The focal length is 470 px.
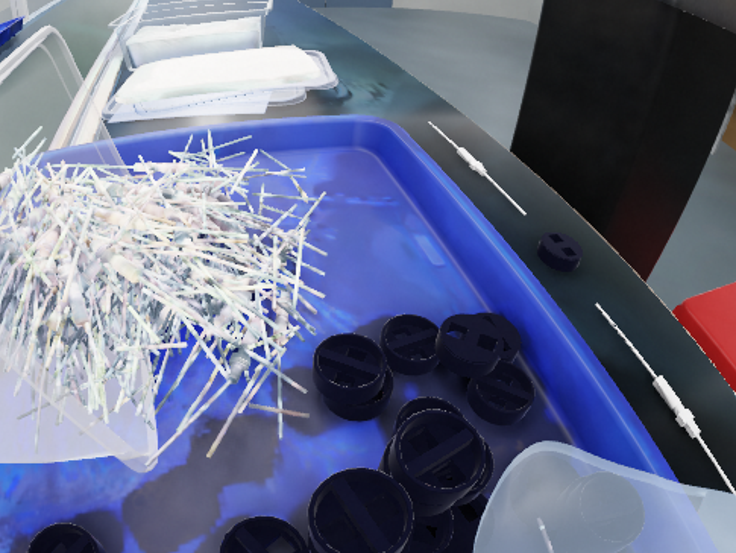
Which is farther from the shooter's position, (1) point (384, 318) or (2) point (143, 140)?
(2) point (143, 140)

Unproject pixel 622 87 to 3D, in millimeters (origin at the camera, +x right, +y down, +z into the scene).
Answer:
(185, -139, 293)

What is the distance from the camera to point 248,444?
0.494ft

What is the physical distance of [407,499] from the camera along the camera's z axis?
10.7cm

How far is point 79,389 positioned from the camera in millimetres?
139

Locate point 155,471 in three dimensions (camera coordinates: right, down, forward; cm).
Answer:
(-7.0, 6.4, 13.7)

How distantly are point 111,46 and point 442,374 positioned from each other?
68.3 cm

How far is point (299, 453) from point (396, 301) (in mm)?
87

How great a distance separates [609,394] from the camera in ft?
0.527

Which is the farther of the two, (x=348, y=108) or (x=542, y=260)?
(x=348, y=108)

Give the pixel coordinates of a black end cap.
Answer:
[41,546]

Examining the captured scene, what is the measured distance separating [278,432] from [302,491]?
0.079 feet

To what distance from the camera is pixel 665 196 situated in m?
0.359

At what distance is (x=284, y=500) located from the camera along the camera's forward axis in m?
0.137

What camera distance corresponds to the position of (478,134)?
379 mm

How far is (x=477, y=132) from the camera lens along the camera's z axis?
0.381 metres

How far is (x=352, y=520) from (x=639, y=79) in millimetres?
327

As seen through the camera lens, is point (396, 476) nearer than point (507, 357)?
Yes
